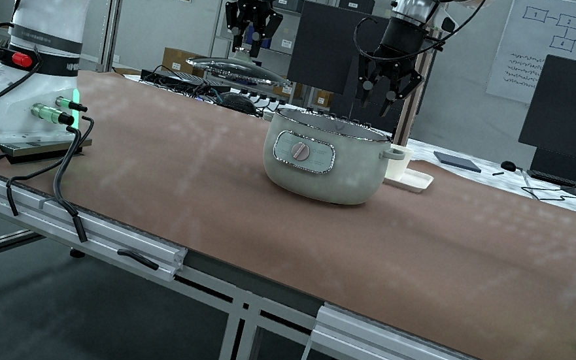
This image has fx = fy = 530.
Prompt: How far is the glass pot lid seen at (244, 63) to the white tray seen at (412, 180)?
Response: distance from the glass pot lid seen at (244, 63) to the white tray seen at (412, 180) is roughly 22.8 inches

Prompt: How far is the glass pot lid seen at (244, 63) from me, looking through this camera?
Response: The distance between the camera and the glass pot lid seen at (244, 63) comes out to 44.6 inches.

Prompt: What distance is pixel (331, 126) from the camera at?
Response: The range from the camera to pixel (331, 126) is 47.0 inches.

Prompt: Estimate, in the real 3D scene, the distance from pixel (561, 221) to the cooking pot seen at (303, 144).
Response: In the real scene, pixel (561, 221) and the cooking pot seen at (303, 144) are separated by 33.0 inches, point to point.

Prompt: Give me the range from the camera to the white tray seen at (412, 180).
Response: As far as I can tell, the white tray seen at (412, 180) is 56.3 inches from the camera.

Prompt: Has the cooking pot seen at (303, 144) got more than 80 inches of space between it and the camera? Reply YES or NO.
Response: NO

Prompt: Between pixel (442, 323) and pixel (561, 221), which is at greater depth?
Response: Between pixel (442, 323) and pixel (561, 221), the greater distance from the camera belongs to pixel (561, 221).

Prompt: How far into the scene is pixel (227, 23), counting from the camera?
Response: The depth at pixel (227, 23) is 45.6 inches.

